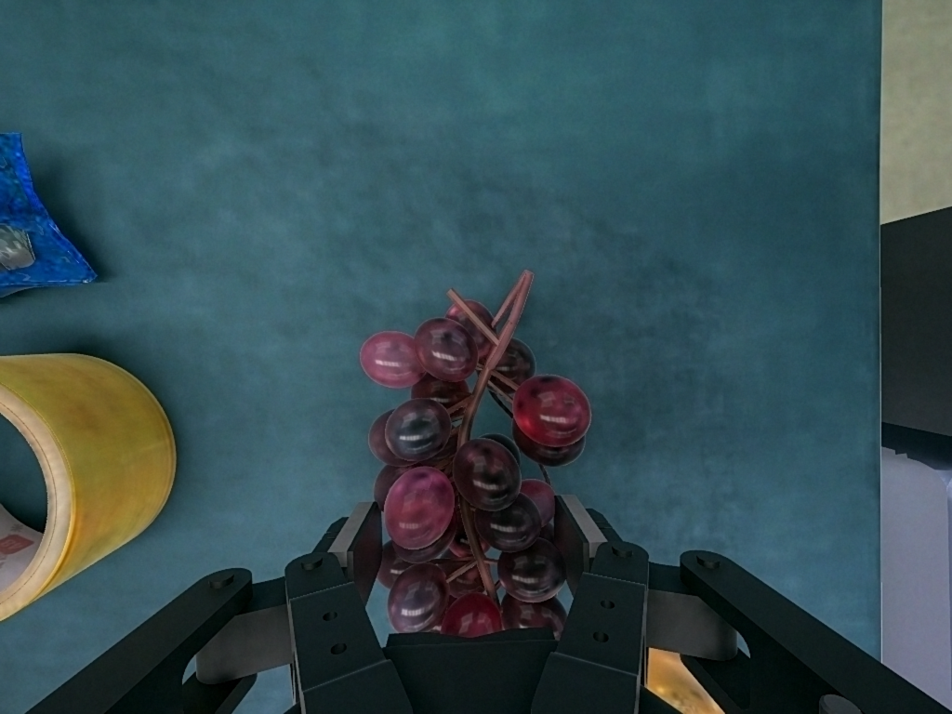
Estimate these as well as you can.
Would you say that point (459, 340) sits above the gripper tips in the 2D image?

Yes.

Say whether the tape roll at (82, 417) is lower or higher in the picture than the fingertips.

In the picture, the tape roll at (82, 417) appears higher than the fingertips.

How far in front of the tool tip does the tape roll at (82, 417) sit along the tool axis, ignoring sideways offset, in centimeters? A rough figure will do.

Approx. 1 centimeter.

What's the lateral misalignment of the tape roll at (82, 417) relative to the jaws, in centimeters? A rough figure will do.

Approximately 14 centimeters to the left.

